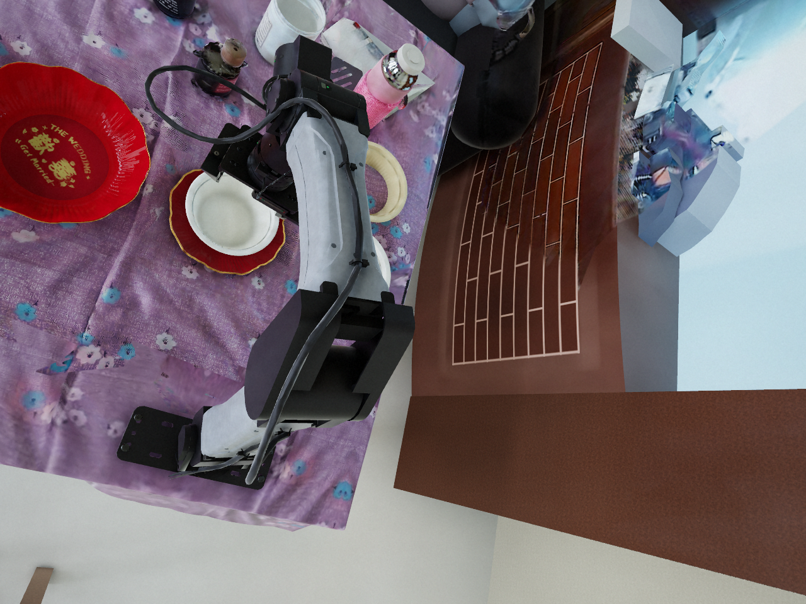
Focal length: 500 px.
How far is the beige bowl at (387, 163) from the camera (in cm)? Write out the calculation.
Physical size ~ 13.9 cm
Edges: (384, 147), (390, 220)
Apparent size = sqrt((390 - 384)**2 + (220 - 147)**2) = 73 px
Distance from the camera = focal length * physical size / apparent size = 500 * 13.9 / 73 = 95.2 cm
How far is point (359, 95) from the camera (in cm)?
47.1
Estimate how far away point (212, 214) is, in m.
0.77
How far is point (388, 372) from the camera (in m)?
0.39
